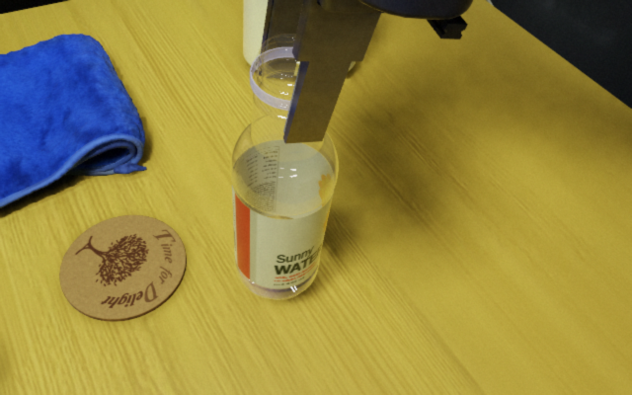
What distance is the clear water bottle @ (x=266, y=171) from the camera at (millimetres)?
approx. 267 mm
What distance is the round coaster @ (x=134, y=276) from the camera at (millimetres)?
approx. 395 mm
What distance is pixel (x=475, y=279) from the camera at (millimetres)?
approx. 429 mm
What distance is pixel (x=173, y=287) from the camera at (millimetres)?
approx. 393 mm
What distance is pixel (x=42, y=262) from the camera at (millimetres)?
approx. 400 mm
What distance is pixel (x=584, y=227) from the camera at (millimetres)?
approx. 477 mm
